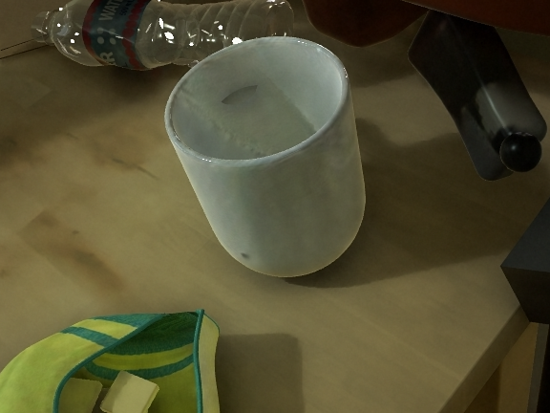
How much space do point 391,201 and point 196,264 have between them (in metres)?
0.11

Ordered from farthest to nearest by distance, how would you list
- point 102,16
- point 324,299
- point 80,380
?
1. point 102,16
2. point 324,299
3. point 80,380

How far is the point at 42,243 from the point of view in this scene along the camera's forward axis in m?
0.41

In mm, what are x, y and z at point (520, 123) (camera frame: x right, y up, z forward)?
(95, 32, 270)

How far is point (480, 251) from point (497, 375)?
239 mm

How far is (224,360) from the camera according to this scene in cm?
33.5

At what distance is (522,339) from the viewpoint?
547mm

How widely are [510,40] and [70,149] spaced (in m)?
0.40

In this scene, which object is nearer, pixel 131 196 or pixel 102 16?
pixel 131 196

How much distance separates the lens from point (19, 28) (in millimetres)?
571

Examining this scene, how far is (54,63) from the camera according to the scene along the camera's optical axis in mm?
532

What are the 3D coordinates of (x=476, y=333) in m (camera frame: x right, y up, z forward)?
(0.091, -0.057, 0.316)

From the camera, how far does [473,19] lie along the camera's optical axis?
0.27m

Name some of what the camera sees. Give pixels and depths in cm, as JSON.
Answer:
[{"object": "white mug", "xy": [288, 112], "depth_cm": 35.7}]

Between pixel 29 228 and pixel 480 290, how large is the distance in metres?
0.26

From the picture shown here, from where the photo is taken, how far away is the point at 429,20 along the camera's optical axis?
0.959ft

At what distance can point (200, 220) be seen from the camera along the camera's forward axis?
1.301 feet

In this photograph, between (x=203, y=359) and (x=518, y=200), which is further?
(x=518, y=200)
